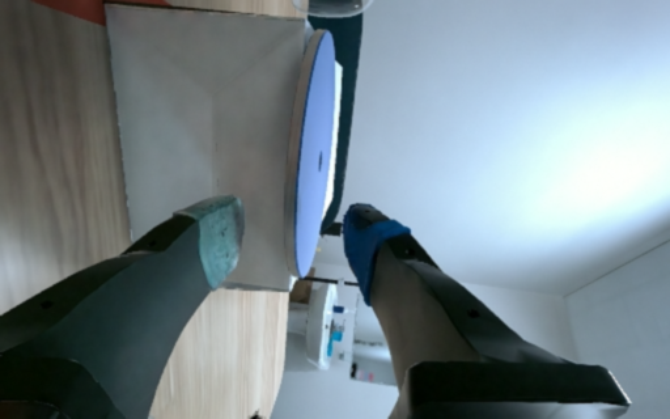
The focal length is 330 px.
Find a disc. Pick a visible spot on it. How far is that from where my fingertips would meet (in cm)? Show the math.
Where the fingertips would meet: pixel (296, 200), depth ~ 12.5 cm
Disc: pixel (300, 166), depth ~ 10.5 cm
Forward = object depth - fingertip depth = 10.5 - 12.5 = -2.0 cm
Right of the fingertips ~ 0.4 cm
Down from the fingertips ~ -1.0 cm
Distance = sqrt(forward**2 + right**2 + down**2) = sqrt((-2.0)**2 + 0.4**2 + (-1.0)**2) = 2.3 cm
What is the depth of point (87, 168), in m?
0.125
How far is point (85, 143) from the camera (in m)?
0.123
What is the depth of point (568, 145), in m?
1.352
